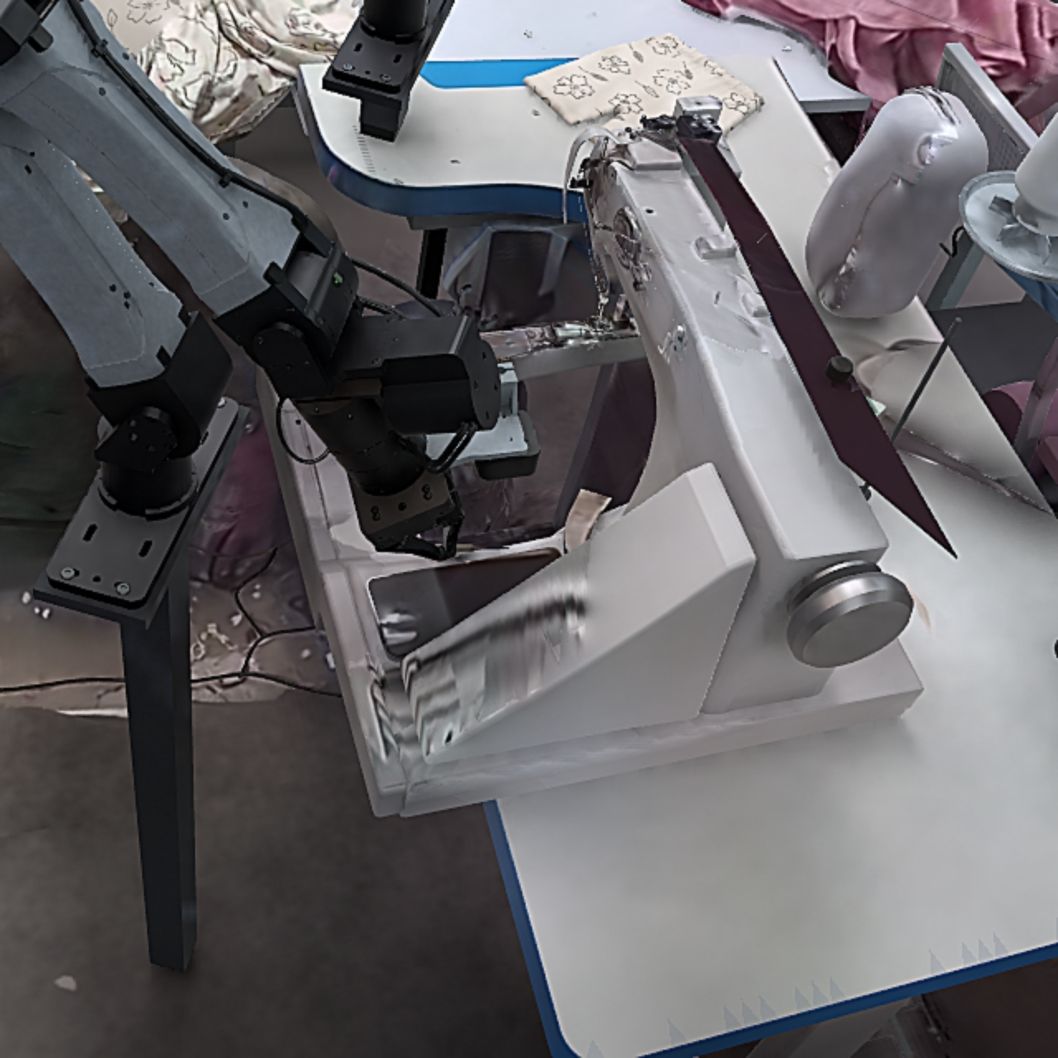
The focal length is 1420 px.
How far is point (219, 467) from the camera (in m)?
1.053
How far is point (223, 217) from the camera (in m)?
0.792
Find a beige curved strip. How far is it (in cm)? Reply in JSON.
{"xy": [581, 523], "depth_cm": 116.8}
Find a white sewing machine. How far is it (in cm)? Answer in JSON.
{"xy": [569, 695], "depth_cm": 99.1}
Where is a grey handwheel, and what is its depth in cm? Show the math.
Position in the image: (847, 629)
Opposite edges: (787, 642), (904, 584)
Span in pixels = √((904 − 787)² + (642 − 584)²) = 131 px
Physical span ≈ 8.4 cm
Distance from the camera = focal length × physical span ÷ span in pixels = 1420 × 8.4 ÷ 131 = 91.1 cm
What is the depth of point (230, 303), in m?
0.824
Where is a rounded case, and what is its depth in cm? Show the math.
Position in the image: (898, 245)
Opposite edges: (831, 312), (956, 97)
Span in pixels = √((956 − 831)² + (312 − 97)²) = 249 px
Physical span ≈ 23.0 cm
Distance from the camera = focal length × physical span ÷ span in pixels = 1420 × 23.0 ÷ 249 = 131.2 cm
